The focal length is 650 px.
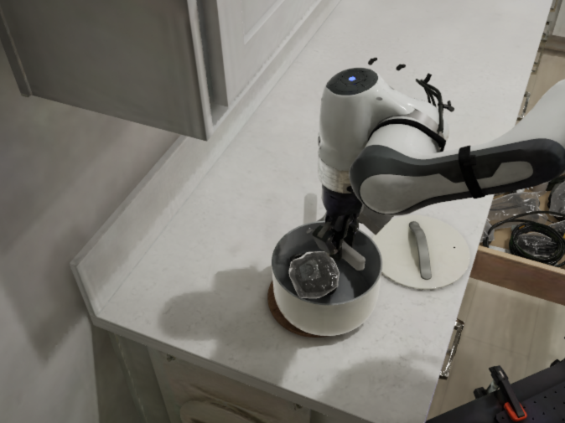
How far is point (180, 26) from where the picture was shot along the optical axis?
2.379ft

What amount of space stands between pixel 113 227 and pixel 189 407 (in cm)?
44.0

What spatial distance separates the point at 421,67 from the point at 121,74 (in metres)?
1.191

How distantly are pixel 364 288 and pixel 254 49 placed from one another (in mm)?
580

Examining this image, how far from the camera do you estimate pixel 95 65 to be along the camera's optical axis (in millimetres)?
826

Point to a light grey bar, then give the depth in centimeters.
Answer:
(358, 264), 109.2 centimeters

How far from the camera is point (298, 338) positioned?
119.4cm

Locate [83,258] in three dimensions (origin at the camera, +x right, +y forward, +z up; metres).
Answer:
(-0.354, 1.149, -0.084)

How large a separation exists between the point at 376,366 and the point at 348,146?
45.1cm

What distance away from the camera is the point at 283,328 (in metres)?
1.211

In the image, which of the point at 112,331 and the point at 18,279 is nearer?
the point at 18,279

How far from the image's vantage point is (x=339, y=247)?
1071 mm

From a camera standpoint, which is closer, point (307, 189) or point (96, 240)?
point (96, 240)

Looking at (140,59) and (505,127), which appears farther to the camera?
(505,127)

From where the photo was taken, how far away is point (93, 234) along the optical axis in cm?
118.8

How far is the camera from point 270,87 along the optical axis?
175.3 centimetres

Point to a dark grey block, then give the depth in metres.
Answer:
(308,277), 1.216 metres

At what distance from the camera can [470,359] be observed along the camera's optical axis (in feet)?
7.332

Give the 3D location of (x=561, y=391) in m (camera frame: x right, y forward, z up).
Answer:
(0.546, 1.270, -0.353)
